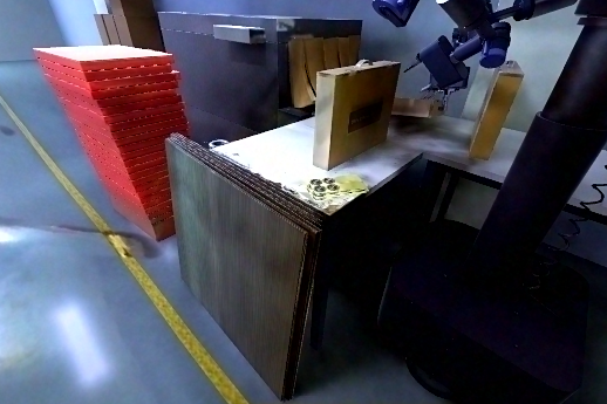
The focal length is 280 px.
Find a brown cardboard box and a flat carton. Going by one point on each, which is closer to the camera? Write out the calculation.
Brown cardboard box: pixel (355, 128), depth: about 100.2 cm
Flat carton: pixel (265, 271), depth: about 85.9 cm
Compare the depths: 85.9 < 100.2
Answer: flat carton
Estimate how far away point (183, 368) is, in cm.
112.2
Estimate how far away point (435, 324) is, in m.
0.904
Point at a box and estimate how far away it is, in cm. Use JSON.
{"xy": [503, 86], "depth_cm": 96.3}
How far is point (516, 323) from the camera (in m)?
0.878
